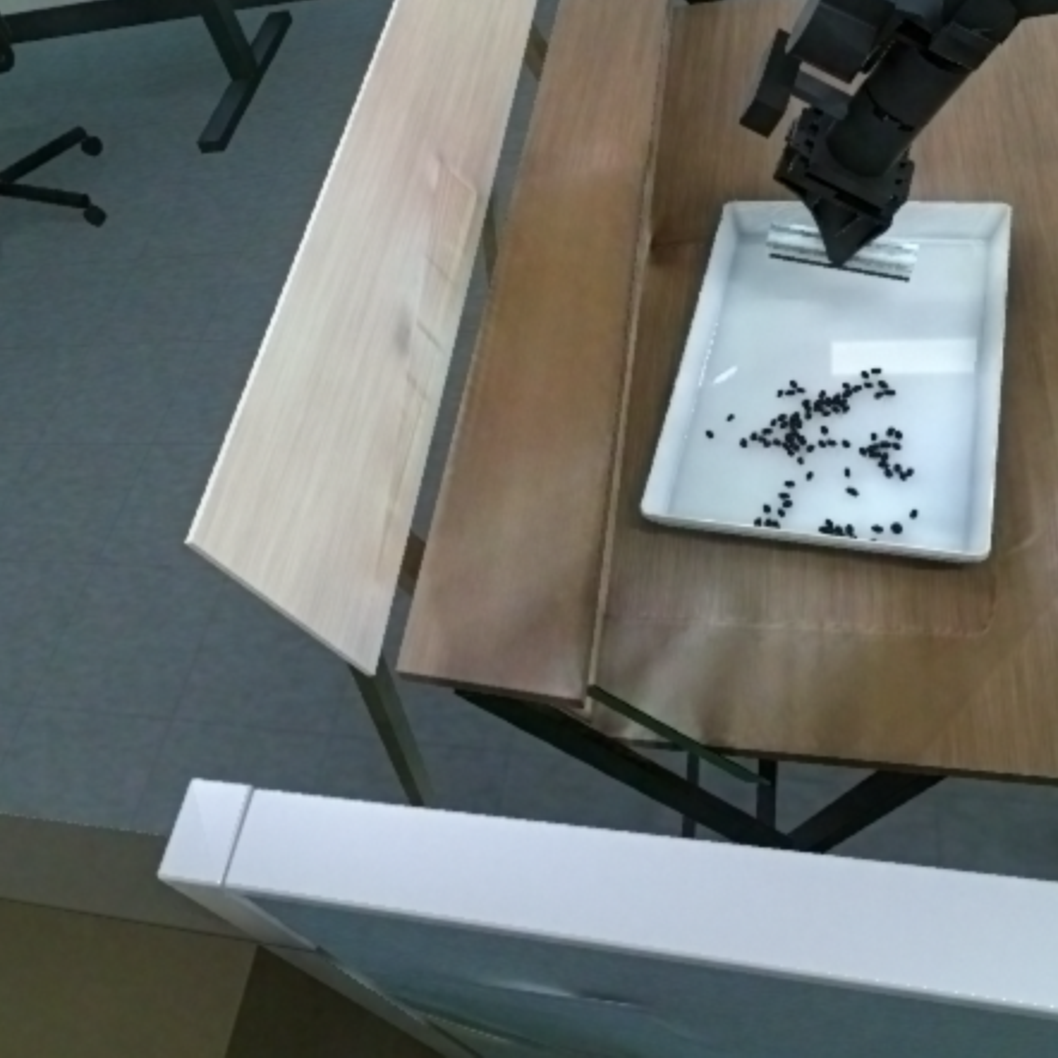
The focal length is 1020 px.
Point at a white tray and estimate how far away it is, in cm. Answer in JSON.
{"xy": [750, 300], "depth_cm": 97.2}
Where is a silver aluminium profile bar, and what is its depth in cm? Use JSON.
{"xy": [879, 262], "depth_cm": 87.4}
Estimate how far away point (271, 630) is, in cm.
181.3
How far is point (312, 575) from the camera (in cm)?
69.4
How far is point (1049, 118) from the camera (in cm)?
102.3
